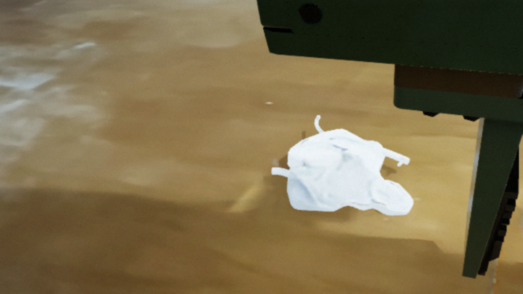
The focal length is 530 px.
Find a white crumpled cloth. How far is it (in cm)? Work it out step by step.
Pixel: (334, 169)
Endpoints: (288, 153), (410, 209)
Apparent size = √((410 - 288)² + (209 - 153)²) = 134 px
Physical size ≈ 5.7 cm
Depth = focal length × physical size / apparent size = 530 × 5.7 / 134 = 22.5 cm
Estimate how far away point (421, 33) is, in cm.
9.0
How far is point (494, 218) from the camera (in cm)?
13.7
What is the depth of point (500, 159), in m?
0.12
